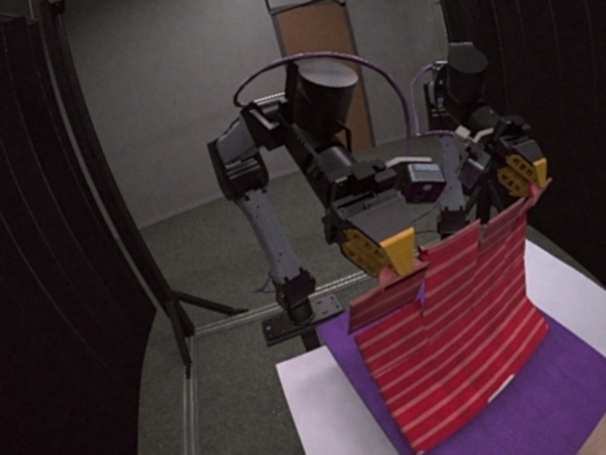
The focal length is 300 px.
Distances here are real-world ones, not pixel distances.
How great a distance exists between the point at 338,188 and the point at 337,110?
7.7 cm

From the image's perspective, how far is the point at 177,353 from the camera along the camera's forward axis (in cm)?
153.2

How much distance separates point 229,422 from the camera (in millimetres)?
1101

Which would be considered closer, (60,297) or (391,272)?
(391,272)

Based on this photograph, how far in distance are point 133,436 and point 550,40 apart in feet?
9.69

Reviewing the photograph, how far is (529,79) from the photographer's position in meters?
1.27

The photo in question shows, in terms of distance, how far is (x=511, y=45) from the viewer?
4.145ft

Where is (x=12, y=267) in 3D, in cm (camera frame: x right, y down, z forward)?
(-107.2, 14.9, 72.4)

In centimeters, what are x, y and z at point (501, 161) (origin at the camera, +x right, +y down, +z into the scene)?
(28.0, -9.3, 35.1)

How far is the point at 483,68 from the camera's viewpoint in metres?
0.30

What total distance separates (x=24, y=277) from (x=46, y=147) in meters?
0.74

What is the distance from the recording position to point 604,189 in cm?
96.5

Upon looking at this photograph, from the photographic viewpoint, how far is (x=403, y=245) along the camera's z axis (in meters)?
0.24

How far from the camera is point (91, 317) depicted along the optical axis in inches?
45.72

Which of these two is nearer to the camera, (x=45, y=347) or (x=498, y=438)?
(x=498, y=438)

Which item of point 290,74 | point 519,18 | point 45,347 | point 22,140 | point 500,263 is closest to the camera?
point 290,74

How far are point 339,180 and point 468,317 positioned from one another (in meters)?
0.27
